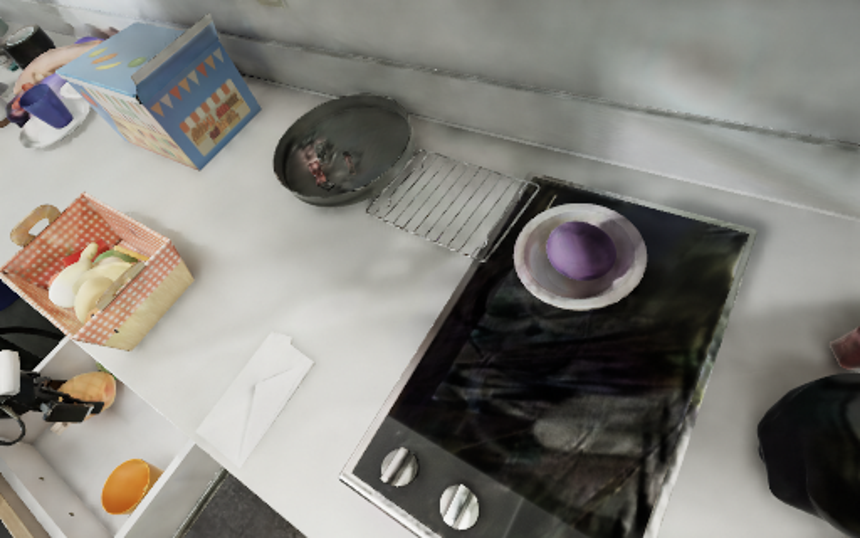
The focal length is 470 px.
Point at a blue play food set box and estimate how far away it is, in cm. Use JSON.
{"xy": [162, 79], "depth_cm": 81.2}
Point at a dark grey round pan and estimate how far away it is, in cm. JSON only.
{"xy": [373, 131], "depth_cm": 86.7}
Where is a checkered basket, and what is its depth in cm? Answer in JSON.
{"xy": [140, 315], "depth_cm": 70.6}
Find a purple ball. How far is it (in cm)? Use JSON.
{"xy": [568, 246], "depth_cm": 56.9}
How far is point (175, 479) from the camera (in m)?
0.68
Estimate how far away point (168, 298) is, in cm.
74.1
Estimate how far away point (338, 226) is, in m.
0.77
